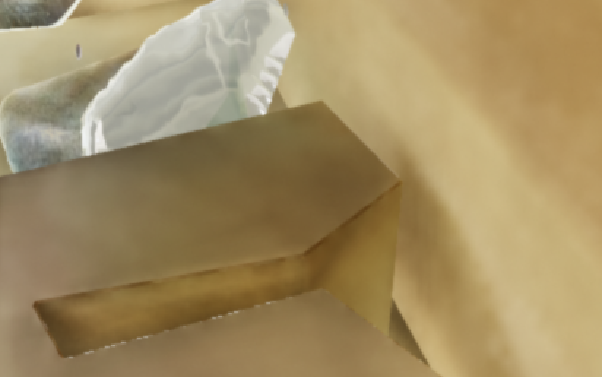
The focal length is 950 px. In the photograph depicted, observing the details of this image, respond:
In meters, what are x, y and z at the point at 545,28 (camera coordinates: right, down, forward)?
(0.027, -0.018, 0.108)

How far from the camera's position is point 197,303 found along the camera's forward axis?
13.3 cm

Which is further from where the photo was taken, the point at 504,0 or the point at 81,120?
the point at 81,120

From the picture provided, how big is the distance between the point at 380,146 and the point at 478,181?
0.125 feet

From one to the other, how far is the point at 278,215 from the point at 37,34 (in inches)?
5.58

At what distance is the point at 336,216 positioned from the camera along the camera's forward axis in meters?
0.14

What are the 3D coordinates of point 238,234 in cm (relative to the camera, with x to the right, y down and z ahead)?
(-0.9, 0.7, 13.5)

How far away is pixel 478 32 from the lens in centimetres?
12.4

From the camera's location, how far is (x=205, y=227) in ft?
0.45

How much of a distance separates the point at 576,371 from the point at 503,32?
0.04 metres

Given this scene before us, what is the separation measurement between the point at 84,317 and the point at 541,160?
0.06 metres

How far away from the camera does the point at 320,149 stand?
0.493 ft

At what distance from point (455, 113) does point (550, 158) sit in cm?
2.5

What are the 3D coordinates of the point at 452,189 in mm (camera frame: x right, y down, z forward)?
(23, 0, 143)

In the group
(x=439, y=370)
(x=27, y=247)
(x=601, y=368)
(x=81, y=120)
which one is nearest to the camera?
(x=601, y=368)

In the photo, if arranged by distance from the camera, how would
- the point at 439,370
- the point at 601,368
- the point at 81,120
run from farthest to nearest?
the point at 81,120 > the point at 439,370 > the point at 601,368

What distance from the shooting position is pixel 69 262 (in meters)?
0.13

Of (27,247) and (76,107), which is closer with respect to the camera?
(27,247)

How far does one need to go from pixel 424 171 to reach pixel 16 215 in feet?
0.21

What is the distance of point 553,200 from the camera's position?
0.376 feet

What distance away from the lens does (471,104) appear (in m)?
0.13

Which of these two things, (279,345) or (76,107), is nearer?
(279,345)

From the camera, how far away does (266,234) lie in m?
0.14
